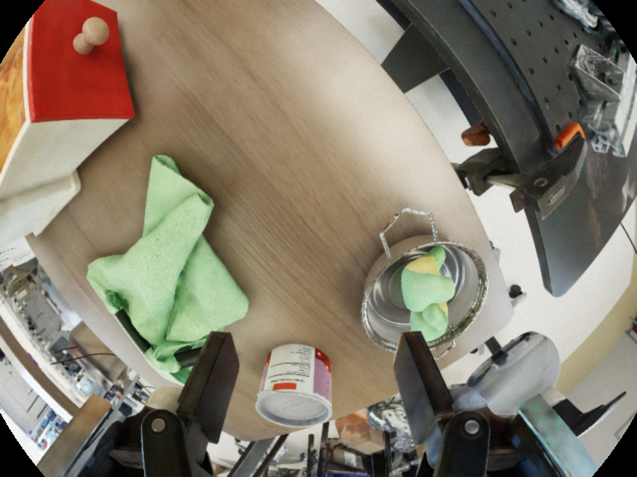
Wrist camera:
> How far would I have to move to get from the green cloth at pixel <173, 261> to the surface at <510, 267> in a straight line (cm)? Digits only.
132.9
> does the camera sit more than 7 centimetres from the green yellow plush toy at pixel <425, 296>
yes
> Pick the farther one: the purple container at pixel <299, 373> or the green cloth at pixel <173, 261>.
purple container
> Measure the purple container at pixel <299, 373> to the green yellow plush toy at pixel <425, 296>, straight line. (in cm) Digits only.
11.7
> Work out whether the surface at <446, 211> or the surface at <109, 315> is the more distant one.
surface at <109, 315>
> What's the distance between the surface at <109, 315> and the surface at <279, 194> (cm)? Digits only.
26.4
